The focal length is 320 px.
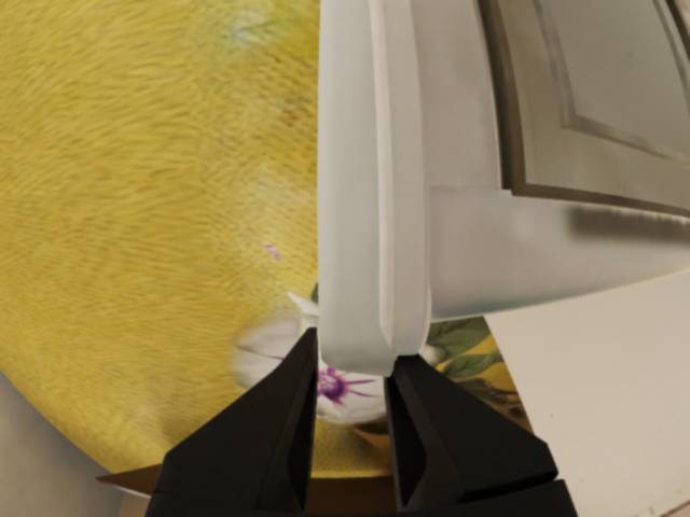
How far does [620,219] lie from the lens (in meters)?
0.084

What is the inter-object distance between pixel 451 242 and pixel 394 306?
0.022 m

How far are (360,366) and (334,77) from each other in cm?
8.2

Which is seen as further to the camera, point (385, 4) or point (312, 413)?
point (312, 413)

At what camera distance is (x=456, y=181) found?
0.260 feet

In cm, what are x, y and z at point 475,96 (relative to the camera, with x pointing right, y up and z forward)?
(3.6, 4.5, 7.7)

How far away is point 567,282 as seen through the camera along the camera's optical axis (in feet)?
0.281

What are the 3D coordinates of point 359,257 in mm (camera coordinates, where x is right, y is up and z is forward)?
(4, 0, 84)

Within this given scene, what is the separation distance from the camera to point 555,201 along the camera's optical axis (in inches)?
3.23

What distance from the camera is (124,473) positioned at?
1096 mm

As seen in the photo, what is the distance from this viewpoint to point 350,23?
0.257ft

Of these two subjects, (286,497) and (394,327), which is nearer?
(286,497)

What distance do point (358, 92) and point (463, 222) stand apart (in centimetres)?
4.5

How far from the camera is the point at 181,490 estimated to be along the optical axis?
0.120 feet

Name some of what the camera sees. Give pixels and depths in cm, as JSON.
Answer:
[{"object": "lidded container", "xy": [339, 233], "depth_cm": 8.4}, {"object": "white plastic storage container", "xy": [562, 287], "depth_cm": 8.6}]

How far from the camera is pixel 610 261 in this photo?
8.5 cm

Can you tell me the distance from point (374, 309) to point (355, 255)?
1.5 cm
